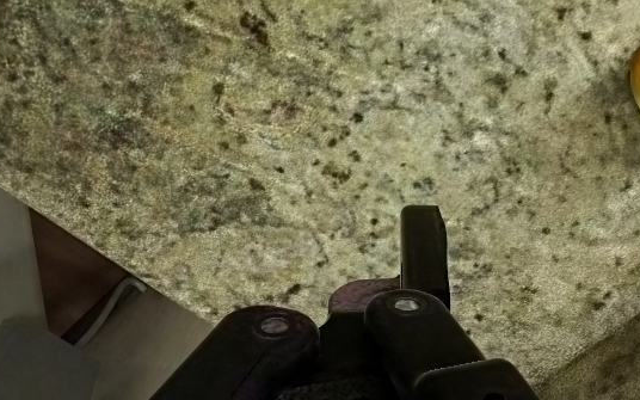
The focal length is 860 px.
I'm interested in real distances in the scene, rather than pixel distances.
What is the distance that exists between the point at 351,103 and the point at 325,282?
11.0cm

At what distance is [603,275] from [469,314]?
7.6 cm

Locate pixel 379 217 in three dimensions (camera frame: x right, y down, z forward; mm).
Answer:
(30, 9, 438)

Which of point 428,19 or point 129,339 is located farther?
point 129,339

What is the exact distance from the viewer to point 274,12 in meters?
0.381

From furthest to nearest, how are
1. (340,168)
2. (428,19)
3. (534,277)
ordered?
(534,277) > (340,168) > (428,19)

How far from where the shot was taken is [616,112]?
392mm

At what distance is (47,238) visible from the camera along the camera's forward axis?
1.559m

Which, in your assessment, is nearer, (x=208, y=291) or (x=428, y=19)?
(x=428, y=19)

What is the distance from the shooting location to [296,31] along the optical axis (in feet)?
1.264

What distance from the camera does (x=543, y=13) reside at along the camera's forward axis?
369 millimetres

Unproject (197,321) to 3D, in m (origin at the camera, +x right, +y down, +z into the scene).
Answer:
(-0.152, 0.153, 1.113)

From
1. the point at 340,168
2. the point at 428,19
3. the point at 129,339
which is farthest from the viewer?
the point at 129,339

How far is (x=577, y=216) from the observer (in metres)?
0.427

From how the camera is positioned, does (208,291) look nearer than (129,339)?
Yes

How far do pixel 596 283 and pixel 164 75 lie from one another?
24.6cm

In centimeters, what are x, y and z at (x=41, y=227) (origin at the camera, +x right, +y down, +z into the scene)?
(-47.5, 4.6, 154.7)

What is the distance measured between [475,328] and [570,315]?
5.3 centimetres

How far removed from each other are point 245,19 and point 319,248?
0.425 ft

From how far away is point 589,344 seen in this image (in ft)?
1.556

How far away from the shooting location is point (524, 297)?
1.507 ft

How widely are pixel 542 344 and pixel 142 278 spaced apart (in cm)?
22.3

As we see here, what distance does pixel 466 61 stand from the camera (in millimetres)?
385
